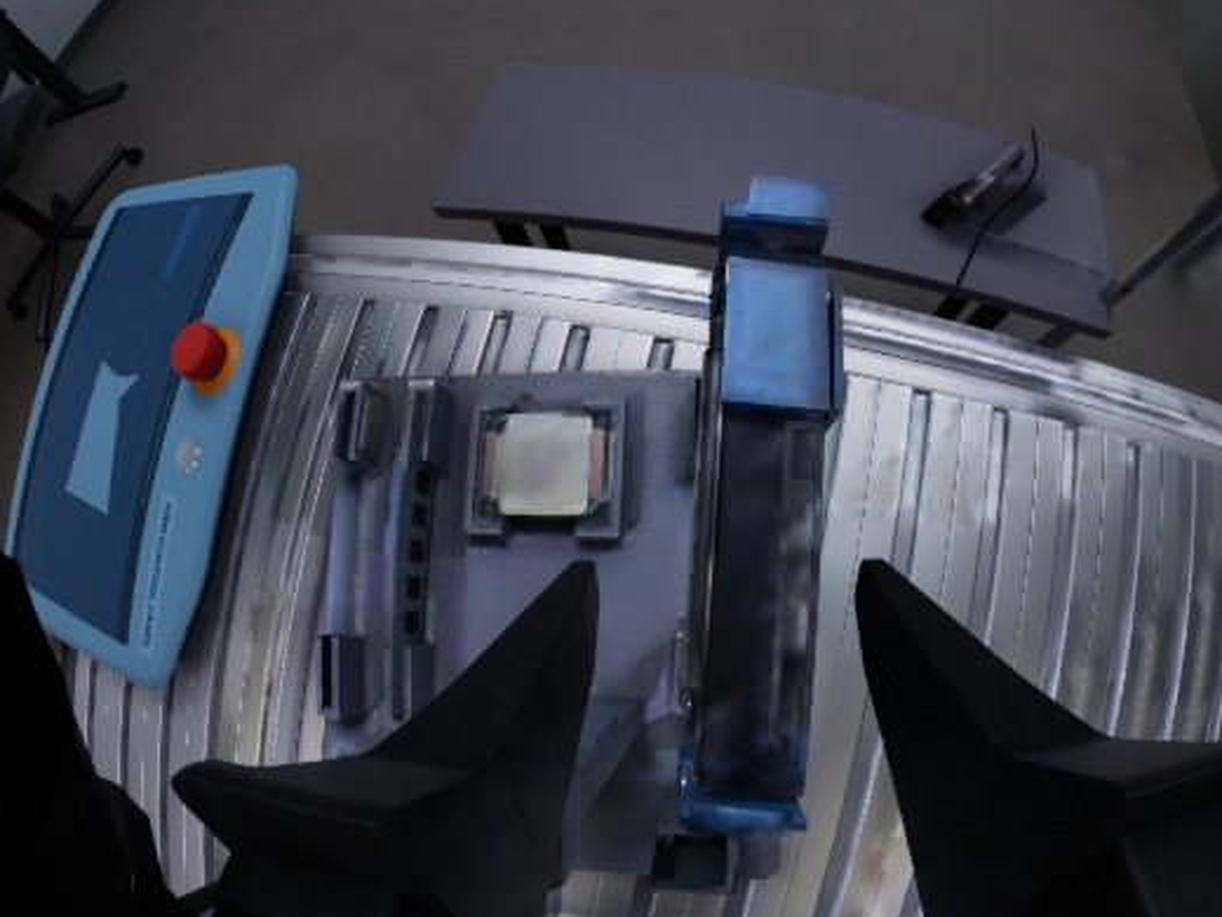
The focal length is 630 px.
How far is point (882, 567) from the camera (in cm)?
10.9
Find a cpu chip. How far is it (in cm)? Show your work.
Location: (513, 462)
Edges: (481, 464), (608, 464)
Apparent span = 608 - 481 = 127 px
Real span ≈ 5.4 cm
Distance from the camera = focal length · real span / apparent span = 630 · 5.4 / 127 = 26.8 cm
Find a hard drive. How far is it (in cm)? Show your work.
Location: (788, 419)
Edges: (693, 501), (822, 510)
Apparent span = √((822 - 693)² + (510 - 501)²) = 129 px
Real span ≈ 2.1 cm
Distance from the camera = focal length · real span / apparent span = 630 · 2.1 / 129 = 10.3 cm
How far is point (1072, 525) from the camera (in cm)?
26.2
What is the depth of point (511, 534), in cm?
25.9
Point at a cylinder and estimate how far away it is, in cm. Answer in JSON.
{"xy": [981, 177], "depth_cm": 59.9}
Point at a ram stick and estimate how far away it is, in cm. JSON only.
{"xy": [412, 490], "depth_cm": 24.0}
